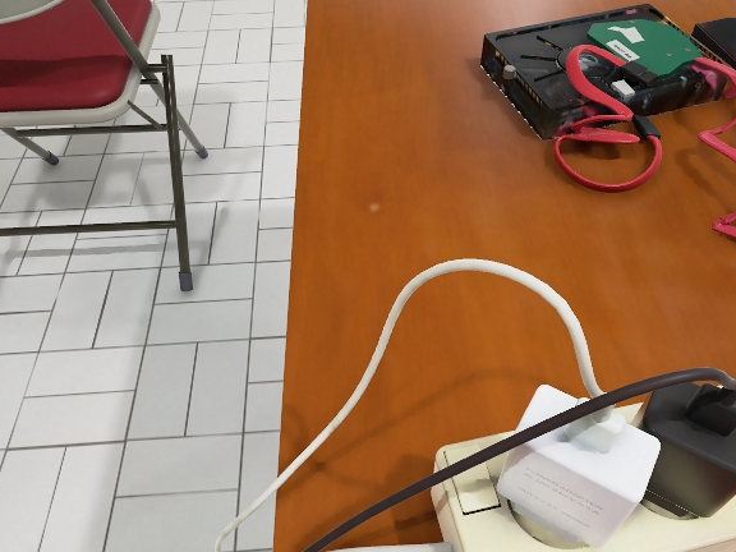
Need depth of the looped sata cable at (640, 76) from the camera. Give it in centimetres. 42.1 cm
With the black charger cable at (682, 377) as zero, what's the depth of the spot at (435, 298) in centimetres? 18.0 cm
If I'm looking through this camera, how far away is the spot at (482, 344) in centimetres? 32.3 cm
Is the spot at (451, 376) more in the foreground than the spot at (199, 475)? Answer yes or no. yes
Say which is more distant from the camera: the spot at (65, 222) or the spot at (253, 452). the spot at (65, 222)
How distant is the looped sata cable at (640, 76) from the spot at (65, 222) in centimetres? 135.8 cm
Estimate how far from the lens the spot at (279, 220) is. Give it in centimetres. 145.8 cm
